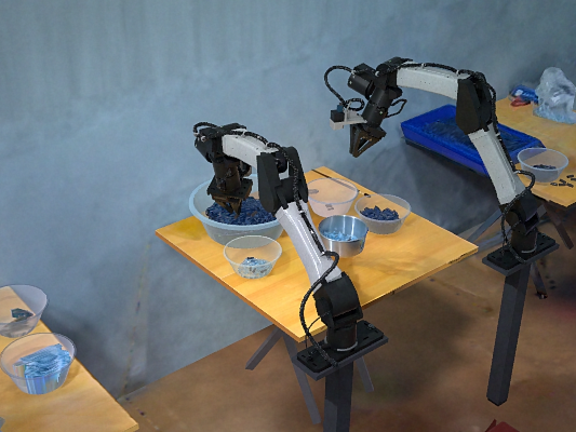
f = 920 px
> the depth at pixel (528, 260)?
Looks like 2.28 metres.
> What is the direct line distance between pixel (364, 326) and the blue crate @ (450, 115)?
approx 1.23 metres
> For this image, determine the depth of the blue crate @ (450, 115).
Estimated at 3.04 metres.
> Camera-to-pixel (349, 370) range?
About 1.99 metres from the camera.
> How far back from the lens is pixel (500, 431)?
Estimated at 2.10 metres.
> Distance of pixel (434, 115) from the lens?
Depth: 2.97 metres.
